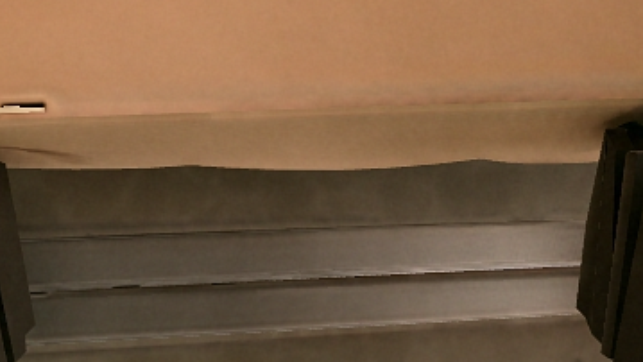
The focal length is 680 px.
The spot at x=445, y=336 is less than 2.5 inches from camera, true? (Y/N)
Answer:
N.
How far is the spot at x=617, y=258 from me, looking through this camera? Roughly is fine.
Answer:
3 inches.
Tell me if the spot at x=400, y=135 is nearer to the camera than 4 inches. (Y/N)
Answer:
Y.
